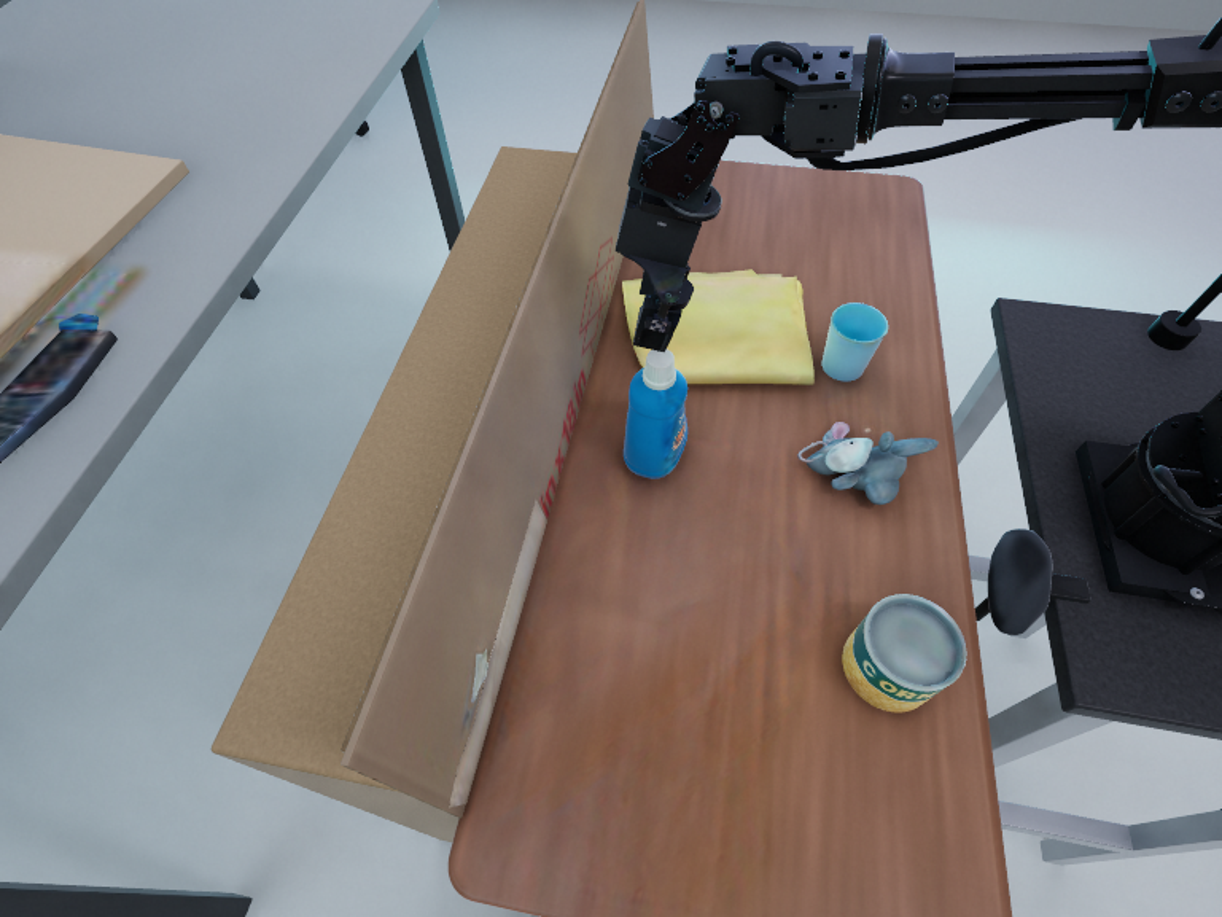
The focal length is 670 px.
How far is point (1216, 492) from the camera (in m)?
0.457
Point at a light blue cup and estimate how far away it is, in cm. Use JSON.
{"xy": [856, 323], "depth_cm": 63.5}
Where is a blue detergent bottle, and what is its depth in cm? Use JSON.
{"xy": [656, 441], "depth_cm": 53.9}
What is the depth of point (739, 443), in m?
0.607
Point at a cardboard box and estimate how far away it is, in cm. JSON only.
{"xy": [408, 542], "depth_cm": 58.3}
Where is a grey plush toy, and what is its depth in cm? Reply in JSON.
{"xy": [864, 475], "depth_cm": 56.0}
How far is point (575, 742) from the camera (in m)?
0.468
